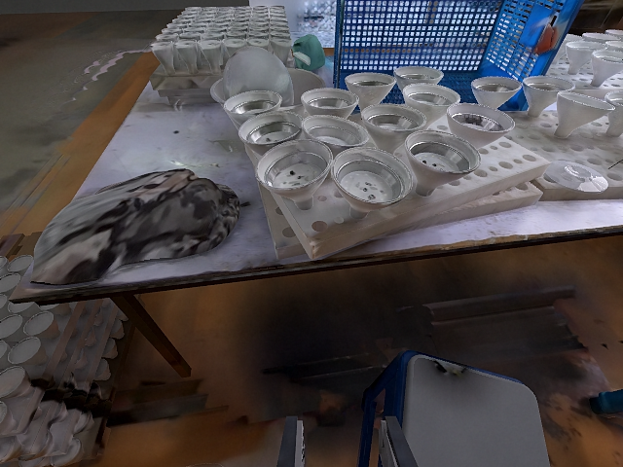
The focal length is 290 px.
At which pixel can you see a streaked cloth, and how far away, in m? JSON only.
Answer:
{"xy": [188, 228], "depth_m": 0.504}

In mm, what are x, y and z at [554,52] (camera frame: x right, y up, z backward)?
(668, 500, -810)

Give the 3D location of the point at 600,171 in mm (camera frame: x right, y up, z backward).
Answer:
(632, 135, -645)

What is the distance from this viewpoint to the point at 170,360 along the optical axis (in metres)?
0.979

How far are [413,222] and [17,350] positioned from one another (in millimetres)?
942

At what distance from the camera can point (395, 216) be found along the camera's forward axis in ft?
1.609

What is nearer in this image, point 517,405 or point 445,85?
point 517,405

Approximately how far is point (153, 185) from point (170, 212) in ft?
0.206

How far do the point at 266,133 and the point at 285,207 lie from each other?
0.544 ft

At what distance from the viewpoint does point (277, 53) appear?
0.855 meters

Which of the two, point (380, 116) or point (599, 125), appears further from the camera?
point (599, 125)

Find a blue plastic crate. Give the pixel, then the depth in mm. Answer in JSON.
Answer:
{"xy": [537, 43], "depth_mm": 852}

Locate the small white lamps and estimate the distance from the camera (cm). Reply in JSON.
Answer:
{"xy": [202, 27], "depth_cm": 94.5}

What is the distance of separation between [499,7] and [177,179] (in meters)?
1.234

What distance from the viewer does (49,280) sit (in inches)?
18.47

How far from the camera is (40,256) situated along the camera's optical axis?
1.555 ft

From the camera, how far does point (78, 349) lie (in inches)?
34.28

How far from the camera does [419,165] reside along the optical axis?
449 mm

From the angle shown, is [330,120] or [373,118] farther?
[373,118]

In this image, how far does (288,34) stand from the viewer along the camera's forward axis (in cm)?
90.8
